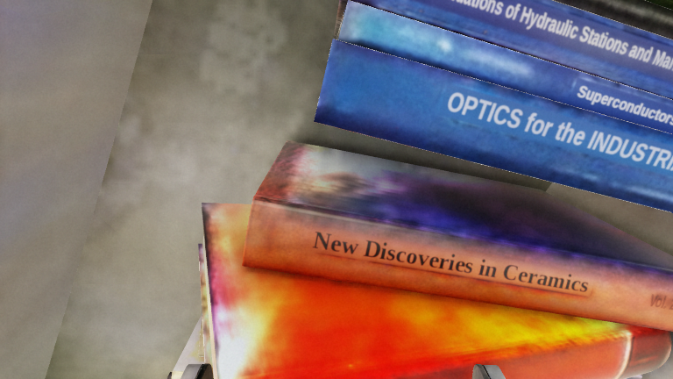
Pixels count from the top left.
Q: How far must the end effector move forward until its tips are level with the salmon book at (464,239)?
[A] 41 millimeters [B] 68 millimeters
A: [A]
Q: How far must the end effector move forward until its tips are level with the spot at (152,134)?
[A] 748 millimeters [B] 388 millimeters [C] 201 millimeters [D] 1441 millimeters
A: [C]
Q: How far must the end effector move forward until its tips are level with the spot at (236,23)?
[A] 361 millimeters [B] 106 millimeters [C] 195 millimeters [D] 668 millimeters
A: [C]
Q: How far must the end effector move forward until its tips are level with the spot at (212,303)? Report lengths in mm.
A: 11 millimeters
Q: left or right to line up w/ the salmon book at (464,239)?
[A] left [B] right
A: [B]
Q: How much up or down, in tool terms, separates the jaws' aim from the spot at (236,23)?
[A] 140 millimeters up [B] 140 millimeters down
A: [A]
Q: Seen from my wrist camera, is the salmon book at (464,239) above or below my line, and how far?
[A] 28 millimeters down [B] 28 millimeters up
A: [B]
